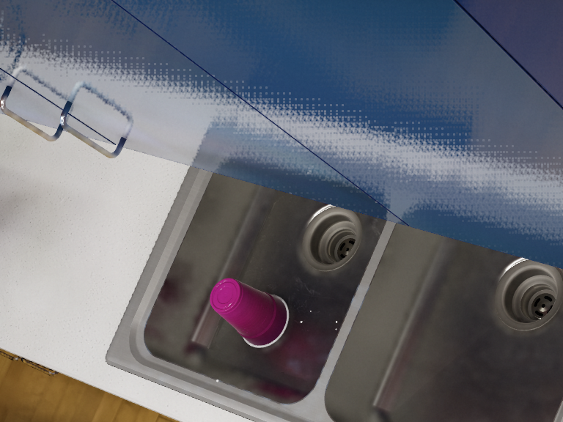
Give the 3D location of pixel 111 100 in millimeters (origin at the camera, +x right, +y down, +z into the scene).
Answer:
(-183, -119, 1898)

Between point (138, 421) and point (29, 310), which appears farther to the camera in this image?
point (138, 421)

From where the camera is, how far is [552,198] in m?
1.493

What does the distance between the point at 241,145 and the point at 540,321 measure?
34.12 inches

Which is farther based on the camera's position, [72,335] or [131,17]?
[72,335]

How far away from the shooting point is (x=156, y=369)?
8.993 ft

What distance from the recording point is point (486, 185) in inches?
60.94

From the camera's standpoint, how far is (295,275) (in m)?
2.833

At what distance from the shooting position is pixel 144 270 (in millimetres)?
2835

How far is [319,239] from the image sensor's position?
2869mm

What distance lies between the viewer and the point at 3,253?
303.5 cm

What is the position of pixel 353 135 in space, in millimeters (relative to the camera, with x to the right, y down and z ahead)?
(65, -68, 1579)

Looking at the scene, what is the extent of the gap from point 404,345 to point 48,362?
0.612m

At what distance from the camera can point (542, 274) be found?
2.615 m

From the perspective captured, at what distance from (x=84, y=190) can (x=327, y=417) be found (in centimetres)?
68.7

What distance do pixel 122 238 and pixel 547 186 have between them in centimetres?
151.5

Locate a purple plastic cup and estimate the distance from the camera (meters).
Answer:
(245, 304), 2.732 meters

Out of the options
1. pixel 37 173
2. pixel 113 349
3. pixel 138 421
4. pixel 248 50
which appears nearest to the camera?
pixel 248 50
